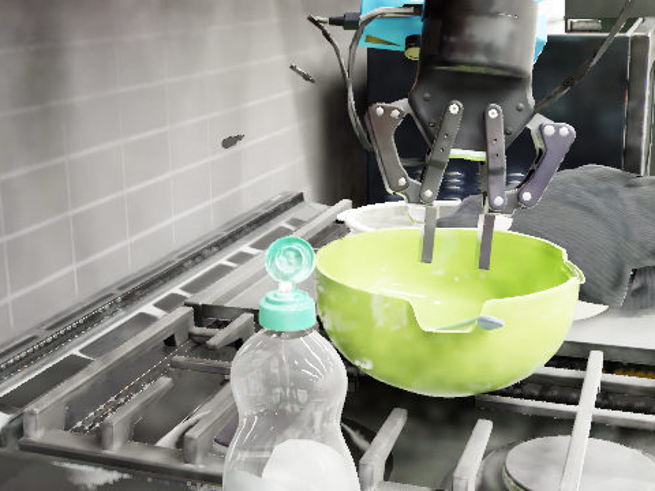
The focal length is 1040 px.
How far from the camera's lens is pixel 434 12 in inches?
26.43

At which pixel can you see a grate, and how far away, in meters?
[118, 434], 0.674 meters

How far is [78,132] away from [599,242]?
450 millimetres

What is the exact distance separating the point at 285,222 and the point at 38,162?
46.9cm

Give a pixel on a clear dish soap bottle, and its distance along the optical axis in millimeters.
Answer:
(274, 422), 538 millimeters

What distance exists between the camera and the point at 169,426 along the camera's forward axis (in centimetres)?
83.2

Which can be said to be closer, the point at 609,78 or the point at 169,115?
the point at 169,115

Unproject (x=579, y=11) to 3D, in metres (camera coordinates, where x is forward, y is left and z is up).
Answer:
(1.904, -0.455, 0.423)

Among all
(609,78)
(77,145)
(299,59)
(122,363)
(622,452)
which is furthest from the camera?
(299,59)

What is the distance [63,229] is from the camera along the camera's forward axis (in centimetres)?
87.8

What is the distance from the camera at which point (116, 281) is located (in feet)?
3.16

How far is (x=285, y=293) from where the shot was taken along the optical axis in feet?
1.77

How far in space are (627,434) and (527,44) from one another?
343 mm

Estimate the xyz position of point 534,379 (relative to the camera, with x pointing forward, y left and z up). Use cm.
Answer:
(81.8, -16.1, -10.5)

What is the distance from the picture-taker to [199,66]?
1.12 meters

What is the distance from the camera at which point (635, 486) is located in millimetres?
683

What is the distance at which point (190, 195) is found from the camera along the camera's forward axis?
1.12 m

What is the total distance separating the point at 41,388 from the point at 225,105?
0.52 metres

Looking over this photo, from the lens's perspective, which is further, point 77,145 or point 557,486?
point 77,145
